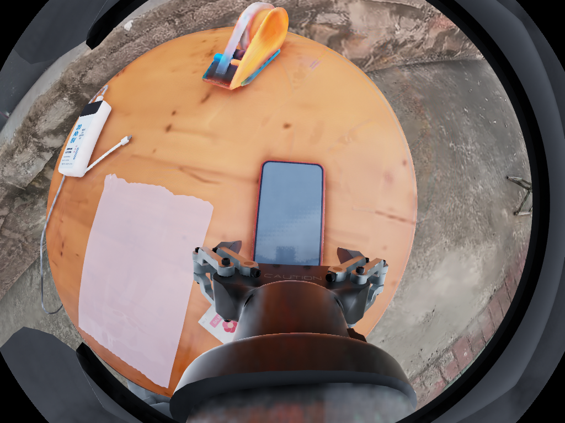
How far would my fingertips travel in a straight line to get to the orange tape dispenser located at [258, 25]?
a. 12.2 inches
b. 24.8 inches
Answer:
a
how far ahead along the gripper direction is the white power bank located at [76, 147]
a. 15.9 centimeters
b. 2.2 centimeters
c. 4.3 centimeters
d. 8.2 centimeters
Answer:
b
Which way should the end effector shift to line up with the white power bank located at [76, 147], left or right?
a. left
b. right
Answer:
a
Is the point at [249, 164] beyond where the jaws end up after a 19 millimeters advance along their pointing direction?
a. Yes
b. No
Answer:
a
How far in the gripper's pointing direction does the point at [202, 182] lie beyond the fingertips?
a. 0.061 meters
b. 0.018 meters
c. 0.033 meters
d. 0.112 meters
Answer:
c
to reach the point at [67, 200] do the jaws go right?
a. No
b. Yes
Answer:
a
